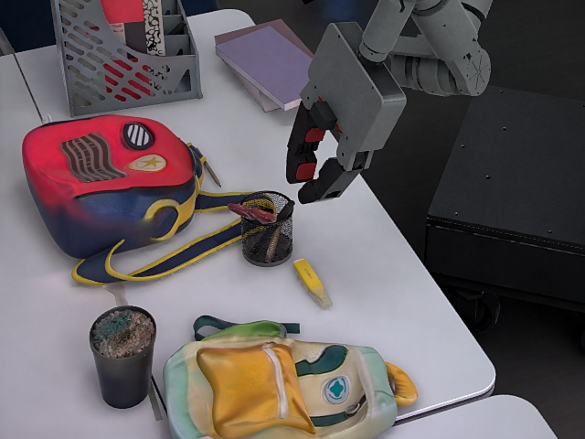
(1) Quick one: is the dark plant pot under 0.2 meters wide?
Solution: yes
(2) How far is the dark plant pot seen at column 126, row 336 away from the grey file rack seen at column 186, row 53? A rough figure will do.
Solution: approx. 0.8 meters
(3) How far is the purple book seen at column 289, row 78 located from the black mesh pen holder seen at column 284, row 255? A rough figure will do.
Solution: approx. 0.5 meters
